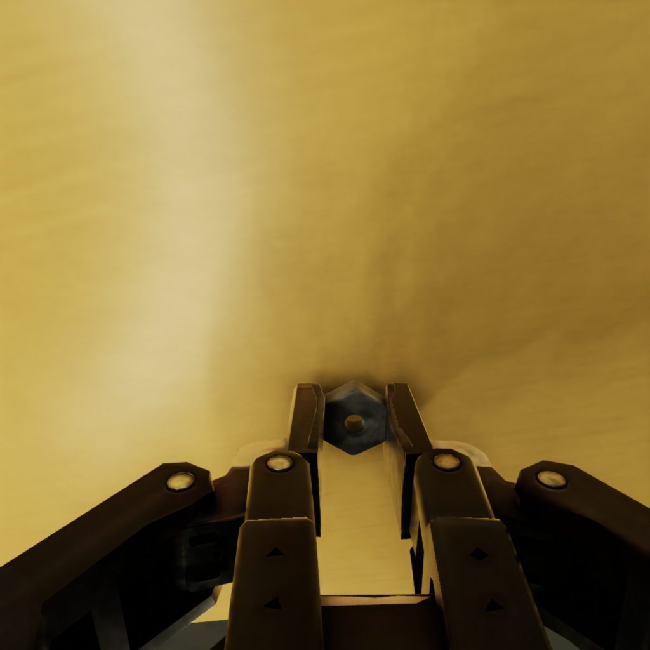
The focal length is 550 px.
The camera is separated from the hex nut at (361, 405) by 14.6 cm.
Taking depth into account, the hex nut at (361, 405) and the point at (406, 83) are 8.3 cm apart.
The distance from the camera to the point at (326, 374) minus the distance to the point at (452, 48) comes out to 2.9 cm.
